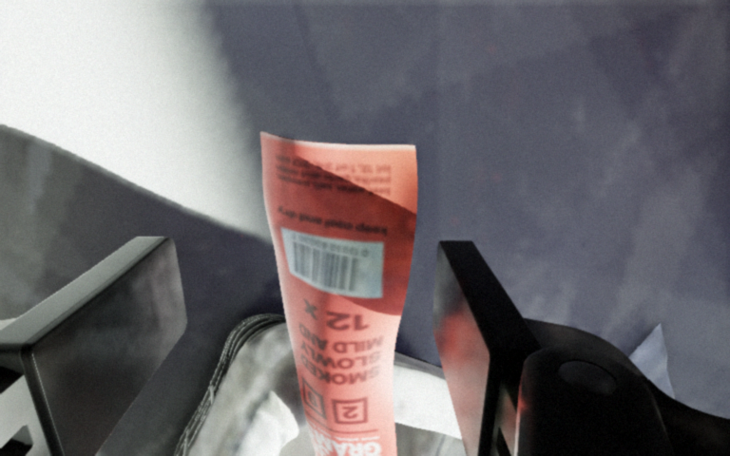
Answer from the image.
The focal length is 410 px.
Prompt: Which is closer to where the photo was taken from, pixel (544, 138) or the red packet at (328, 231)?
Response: The red packet at (328, 231).

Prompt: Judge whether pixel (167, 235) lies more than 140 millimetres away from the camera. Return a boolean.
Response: True

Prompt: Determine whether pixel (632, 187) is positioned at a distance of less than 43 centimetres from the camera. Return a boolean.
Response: True

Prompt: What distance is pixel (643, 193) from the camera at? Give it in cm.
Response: 30.7 centimetres.

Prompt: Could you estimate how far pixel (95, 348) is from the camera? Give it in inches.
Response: 2.3 inches.

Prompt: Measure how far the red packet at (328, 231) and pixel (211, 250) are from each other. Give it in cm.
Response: 11.5 centimetres.

